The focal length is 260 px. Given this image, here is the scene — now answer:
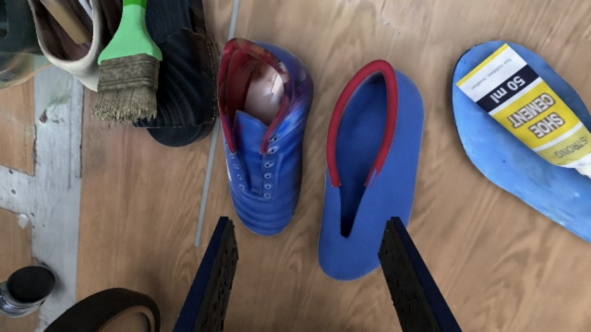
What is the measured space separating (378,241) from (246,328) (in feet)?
0.849

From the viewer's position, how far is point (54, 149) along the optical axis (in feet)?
1.308

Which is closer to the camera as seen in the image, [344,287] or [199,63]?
[199,63]

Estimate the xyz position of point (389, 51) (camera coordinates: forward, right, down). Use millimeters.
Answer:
(262, 94, -115)

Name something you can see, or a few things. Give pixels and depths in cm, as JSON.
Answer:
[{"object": "blue sneaker", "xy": [255, 97], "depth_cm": 30.0}, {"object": "yellow glue tube", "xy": [560, 145], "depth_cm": 20.2}, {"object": "blue shoe", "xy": [367, 142], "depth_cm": 28.1}, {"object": "green handled brush", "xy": [127, 77], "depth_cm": 23.1}]

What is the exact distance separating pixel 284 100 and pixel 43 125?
40.4cm

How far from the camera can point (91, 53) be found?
0.281 m

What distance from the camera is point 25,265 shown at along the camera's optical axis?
0.478 m

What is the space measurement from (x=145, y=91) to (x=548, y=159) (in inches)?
13.36

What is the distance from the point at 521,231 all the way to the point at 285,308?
29.4cm

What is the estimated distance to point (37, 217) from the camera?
0.441 meters

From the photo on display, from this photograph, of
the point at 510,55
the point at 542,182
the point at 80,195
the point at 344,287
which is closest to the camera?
the point at 510,55

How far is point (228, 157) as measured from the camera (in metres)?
0.277

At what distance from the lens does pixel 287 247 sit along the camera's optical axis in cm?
34.0

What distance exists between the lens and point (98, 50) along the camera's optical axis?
0.281 metres

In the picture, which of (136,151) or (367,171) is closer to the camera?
(367,171)

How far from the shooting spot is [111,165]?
379 millimetres

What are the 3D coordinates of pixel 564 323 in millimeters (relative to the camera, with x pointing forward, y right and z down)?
(280, 289, 169)
